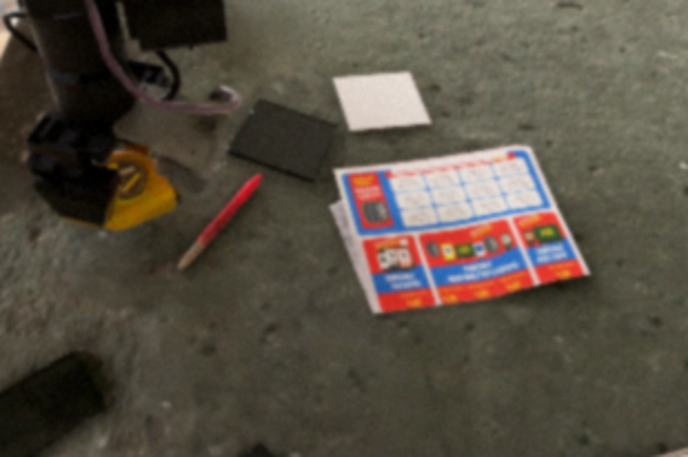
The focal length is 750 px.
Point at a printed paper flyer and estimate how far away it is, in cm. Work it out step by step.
Pixel: (433, 207)
Opposite edges: (344, 242), (561, 213)
Size in the image = √((561 - 344)² + (242 - 213)²) = 219 px
Actual size ≈ 21.7 cm
Distance from the camera = focal length × actual size / size in the image = 750 × 21.7 / 219 = 74.3 cm
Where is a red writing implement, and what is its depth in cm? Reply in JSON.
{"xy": [203, 240], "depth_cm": 67.7}
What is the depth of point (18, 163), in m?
0.73
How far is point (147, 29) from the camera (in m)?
0.48
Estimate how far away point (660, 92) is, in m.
0.89
